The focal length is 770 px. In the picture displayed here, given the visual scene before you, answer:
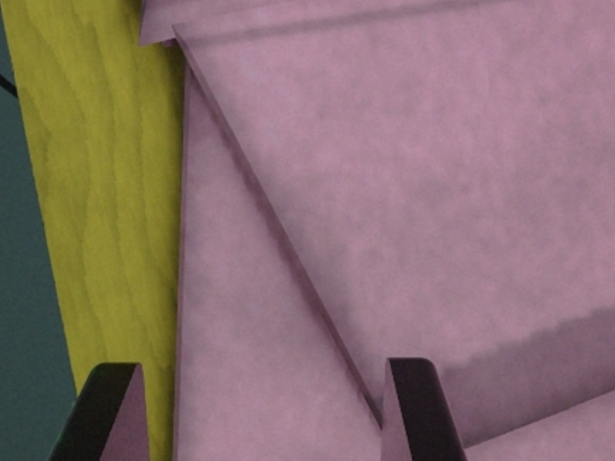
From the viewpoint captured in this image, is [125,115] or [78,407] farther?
[125,115]

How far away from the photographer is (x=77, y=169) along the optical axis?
0.451 feet

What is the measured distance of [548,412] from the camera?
0.412 ft

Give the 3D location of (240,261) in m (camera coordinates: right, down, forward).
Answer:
(-0.011, 0.005, 0.129)

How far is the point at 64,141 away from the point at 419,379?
80mm

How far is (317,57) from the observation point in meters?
0.125

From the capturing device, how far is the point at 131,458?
9.6 cm

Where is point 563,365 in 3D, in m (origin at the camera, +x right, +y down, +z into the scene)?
(0.042, 0.022, 0.126)

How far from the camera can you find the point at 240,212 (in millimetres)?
129

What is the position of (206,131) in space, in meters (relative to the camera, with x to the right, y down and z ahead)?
(-0.017, -0.017, 0.129)

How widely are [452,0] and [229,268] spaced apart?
5.8 cm

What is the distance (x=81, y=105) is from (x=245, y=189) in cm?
3.5

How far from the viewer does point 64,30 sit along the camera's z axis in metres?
0.137

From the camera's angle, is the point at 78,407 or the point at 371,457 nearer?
the point at 78,407

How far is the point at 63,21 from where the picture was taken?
13.7 cm

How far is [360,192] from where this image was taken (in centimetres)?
12.5

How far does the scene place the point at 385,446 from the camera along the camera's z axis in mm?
103

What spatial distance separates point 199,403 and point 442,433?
5.6 centimetres

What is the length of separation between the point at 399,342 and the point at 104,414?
0.053 m

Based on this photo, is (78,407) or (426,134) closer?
(78,407)

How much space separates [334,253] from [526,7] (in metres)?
0.051
